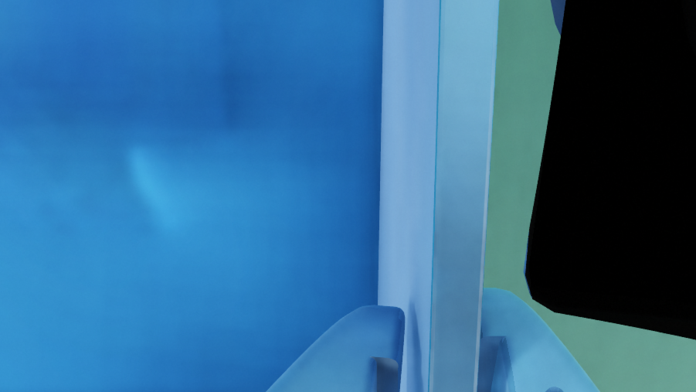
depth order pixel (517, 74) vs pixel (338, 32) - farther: pixel (517, 74)
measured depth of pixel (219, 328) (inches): 6.3
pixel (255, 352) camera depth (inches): 6.4
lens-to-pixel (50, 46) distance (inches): 5.5
